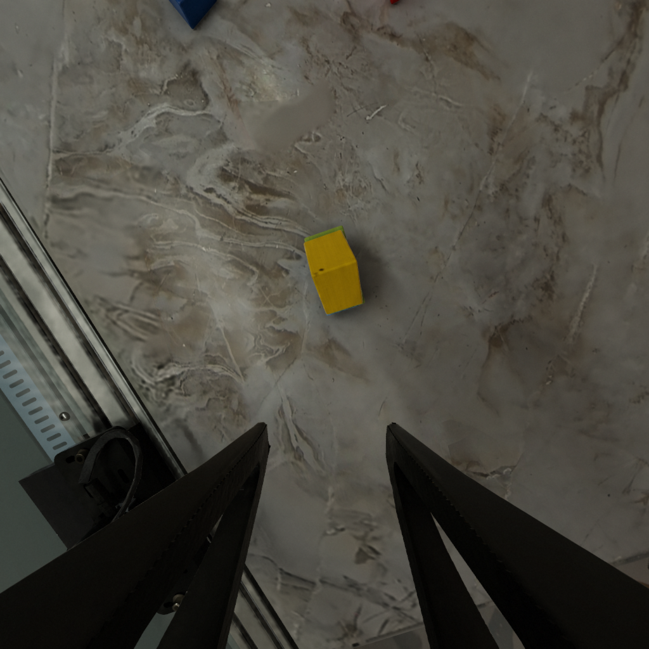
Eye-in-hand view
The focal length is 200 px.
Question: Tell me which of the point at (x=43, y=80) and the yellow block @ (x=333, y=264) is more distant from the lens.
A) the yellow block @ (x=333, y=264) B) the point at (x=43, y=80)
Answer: B

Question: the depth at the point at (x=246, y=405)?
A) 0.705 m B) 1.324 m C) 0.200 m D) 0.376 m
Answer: C

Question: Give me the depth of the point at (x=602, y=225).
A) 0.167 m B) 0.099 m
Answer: A

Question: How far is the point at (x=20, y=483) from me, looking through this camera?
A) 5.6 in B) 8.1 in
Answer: B

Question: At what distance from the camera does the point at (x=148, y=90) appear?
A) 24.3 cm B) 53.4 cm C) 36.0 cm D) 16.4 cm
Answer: D

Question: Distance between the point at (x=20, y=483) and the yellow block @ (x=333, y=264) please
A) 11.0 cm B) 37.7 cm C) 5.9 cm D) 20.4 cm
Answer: B

